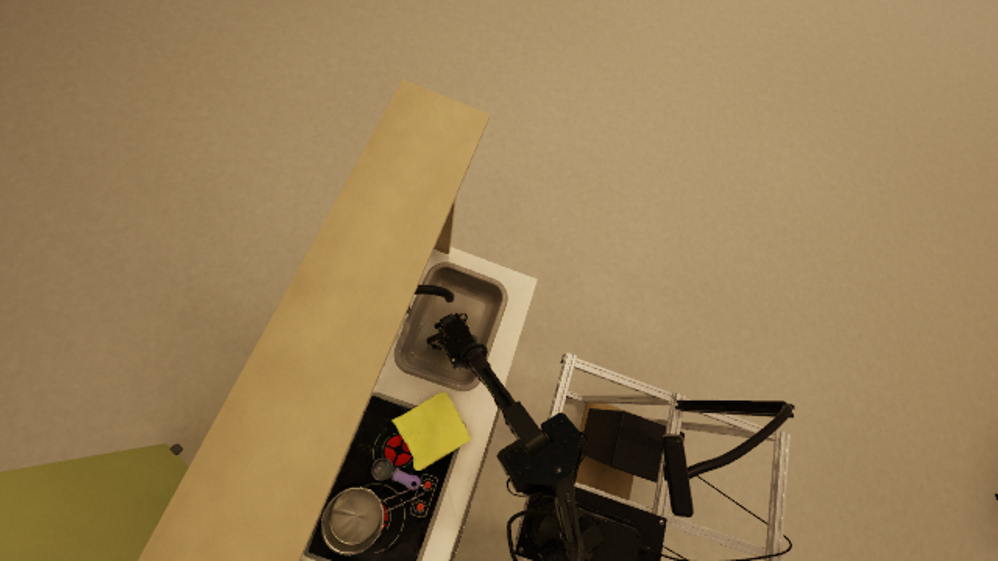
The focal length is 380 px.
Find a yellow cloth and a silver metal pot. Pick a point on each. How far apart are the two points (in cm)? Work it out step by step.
Yellow cloth: at (426, 437), depth ≈ 71.4 cm
Silver metal pot: at (359, 524), depth ≈ 66.2 cm
Gap across the image ≈ 16.7 cm
Depth gap = 71.4 - 66.2 = 5.2 cm
Distance = √(gap across the image² + depth gap²) = √(16.7² + 5.2²) = 17.5 cm
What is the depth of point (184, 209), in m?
1.436
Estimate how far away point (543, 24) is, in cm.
200.3
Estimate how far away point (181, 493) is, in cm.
28.9
